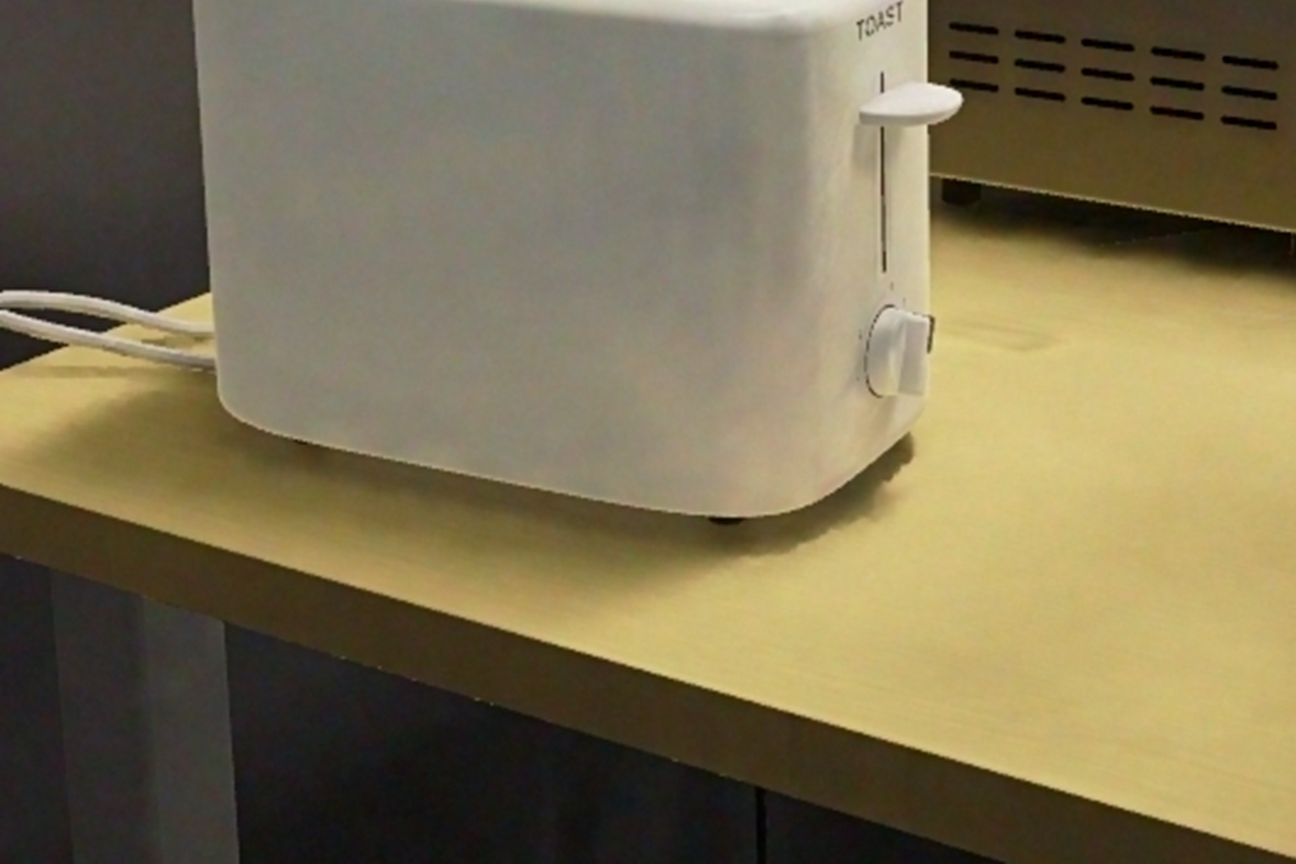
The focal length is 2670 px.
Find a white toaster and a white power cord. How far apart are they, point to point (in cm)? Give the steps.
White toaster: pixel (660, 259), depth ≈ 77.7 cm
White power cord: pixel (169, 355), depth ≈ 94.9 cm
Difference across the image ≈ 18.8 cm
Depth difference = 94.9 − 77.7 = 17.2 cm
Straight-line distance = √(difference across the image² + depth difference²) = √(18.8² + 17.2²) = 25.5 cm
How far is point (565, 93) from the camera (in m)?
0.778
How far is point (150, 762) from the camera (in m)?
0.939
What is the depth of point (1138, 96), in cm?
104.8
